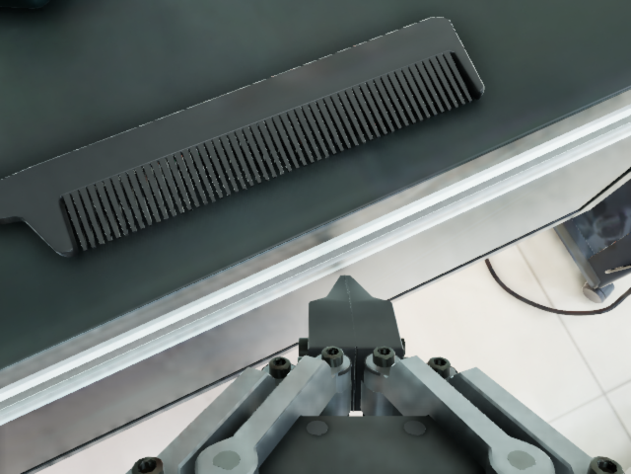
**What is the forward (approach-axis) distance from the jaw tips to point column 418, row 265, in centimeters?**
Approx. 6.1 centimeters

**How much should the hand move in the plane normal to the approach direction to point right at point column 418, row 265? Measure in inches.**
1.5 inches to the right, then 1.0 inches down

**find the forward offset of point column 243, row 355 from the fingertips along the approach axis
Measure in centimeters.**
Approx. 5.3 centimeters

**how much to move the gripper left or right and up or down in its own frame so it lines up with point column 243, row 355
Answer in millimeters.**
46 millimeters to the left, then 70 millimeters down

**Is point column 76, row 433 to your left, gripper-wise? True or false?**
True

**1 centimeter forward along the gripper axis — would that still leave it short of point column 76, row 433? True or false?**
True

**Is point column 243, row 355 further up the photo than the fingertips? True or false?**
False

